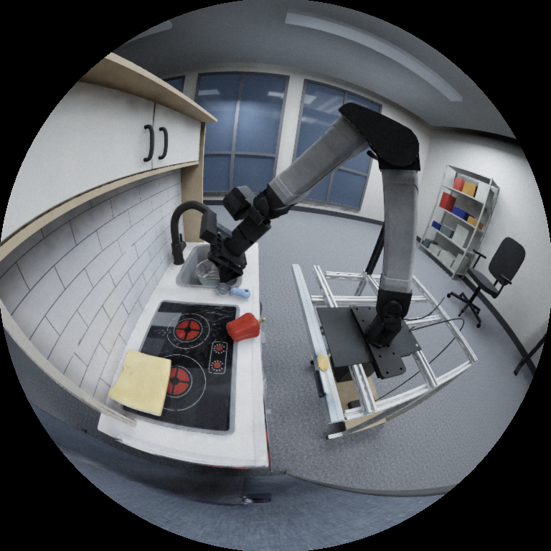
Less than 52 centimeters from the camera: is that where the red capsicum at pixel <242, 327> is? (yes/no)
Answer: Yes.
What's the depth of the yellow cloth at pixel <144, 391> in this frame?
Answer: ~21.6 centimeters.
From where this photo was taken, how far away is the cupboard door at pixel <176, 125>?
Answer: ~27.9 centimeters.
